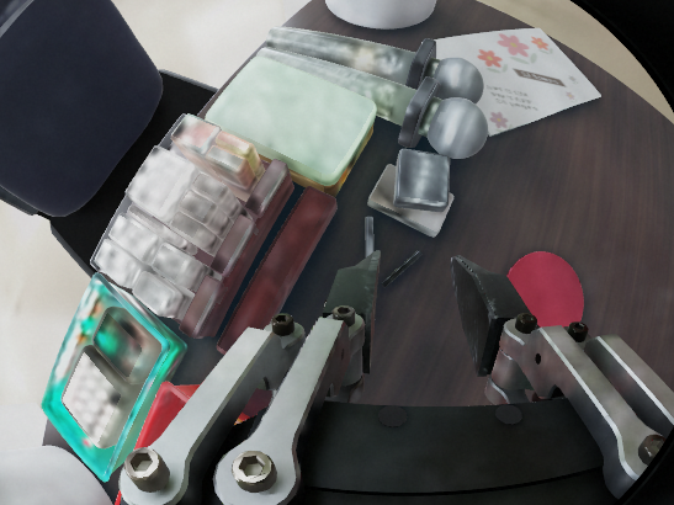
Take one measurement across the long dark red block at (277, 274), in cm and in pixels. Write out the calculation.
Physical span ≈ 3.1 cm
Edges: (259, 264), (294, 284)
Span in the image = √((294 − 259)² + (284 − 264)²) = 40 px
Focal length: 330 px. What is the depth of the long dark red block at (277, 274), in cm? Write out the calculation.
Distance = focal length × physical span / span in the image = 330 × 3.1 / 40 = 25.6 cm
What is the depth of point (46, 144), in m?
0.32
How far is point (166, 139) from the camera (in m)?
0.23
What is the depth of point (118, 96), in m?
0.42
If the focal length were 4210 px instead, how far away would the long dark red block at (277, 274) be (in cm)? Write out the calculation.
Distance = focal length × physical span / span in the image = 4210 × 3.1 / 40 = 326.3 cm
